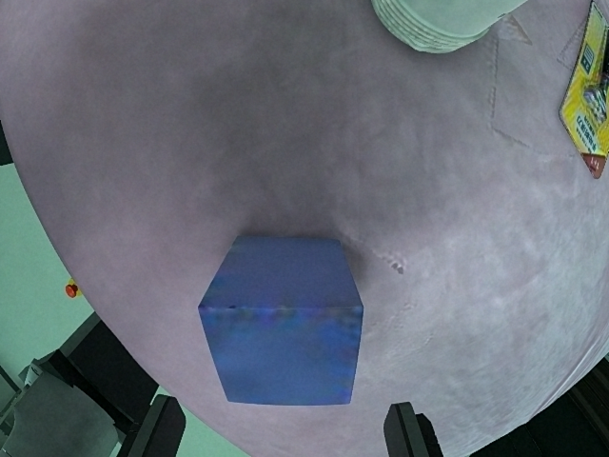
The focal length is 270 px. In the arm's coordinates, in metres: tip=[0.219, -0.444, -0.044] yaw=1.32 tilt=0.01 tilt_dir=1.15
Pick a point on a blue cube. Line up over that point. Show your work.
Blue cube: pixel (284, 304)
Where the gripper would land: (284, 372)
Offset right in the image ≈ 0.001 m
Offset up in the image ≈ 0.037 m
Image right, in the arm's axes = (cos(yaw), sin(yaw)) = (cos(1.32), sin(1.32)) = (0.248, 0.969)
Image up, in the arm's axes = (-sin(yaw), cos(yaw)) = (-0.969, 0.248)
Move = offset right * image right + offset up * image up = 0.001 * (0.248, 0.969) + 0.037 * (-0.969, 0.248) = (-0.036, 0.010) m
Target = tip + move = (0.219, -0.444) + (-0.036, 0.010) = (0.183, -0.434) m
Distance to move = sqrt((-0.036)^2 + 0.010^2) = 0.037 m
Lined up already (within 0.02 m)? 0.037 >= 0.02, so no
